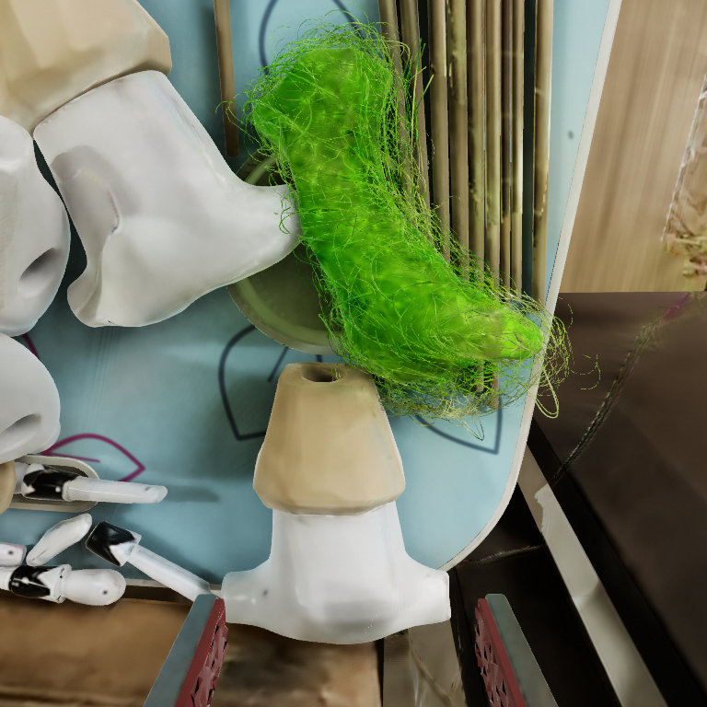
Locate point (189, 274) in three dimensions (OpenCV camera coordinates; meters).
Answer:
(-0.044, -0.021, 0.153)

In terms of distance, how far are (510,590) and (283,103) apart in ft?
0.88

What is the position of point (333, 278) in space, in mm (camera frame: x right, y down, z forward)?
(-6, -21, 161)

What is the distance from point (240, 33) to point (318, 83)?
39 millimetres

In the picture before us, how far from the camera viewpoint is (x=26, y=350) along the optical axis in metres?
0.16

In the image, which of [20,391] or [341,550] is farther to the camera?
[341,550]

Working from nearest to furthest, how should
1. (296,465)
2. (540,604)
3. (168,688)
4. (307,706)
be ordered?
(168,688), (296,465), (307,706), (540,604)

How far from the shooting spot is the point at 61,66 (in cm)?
13.5

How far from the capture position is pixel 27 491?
0.21 meters

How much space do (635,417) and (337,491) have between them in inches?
11.25

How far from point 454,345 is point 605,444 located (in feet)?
0.80

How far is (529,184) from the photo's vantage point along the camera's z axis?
18.0 centimetres

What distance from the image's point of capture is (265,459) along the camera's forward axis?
7.08 inches

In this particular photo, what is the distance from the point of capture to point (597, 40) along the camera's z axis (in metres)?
0.17

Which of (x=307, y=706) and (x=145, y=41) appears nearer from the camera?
(x=145, y=41)

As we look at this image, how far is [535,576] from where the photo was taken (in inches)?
12.38

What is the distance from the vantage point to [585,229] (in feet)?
1.50
